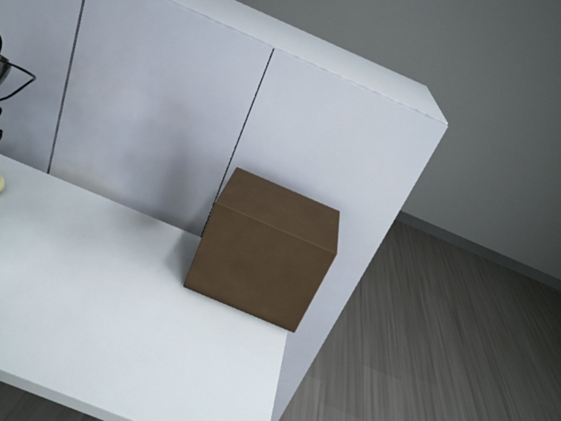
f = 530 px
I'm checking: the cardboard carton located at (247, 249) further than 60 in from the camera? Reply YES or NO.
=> NO
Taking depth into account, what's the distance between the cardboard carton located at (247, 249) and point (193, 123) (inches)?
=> Roughly 14.6 in.
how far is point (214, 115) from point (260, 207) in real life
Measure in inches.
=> About 11.5 in.
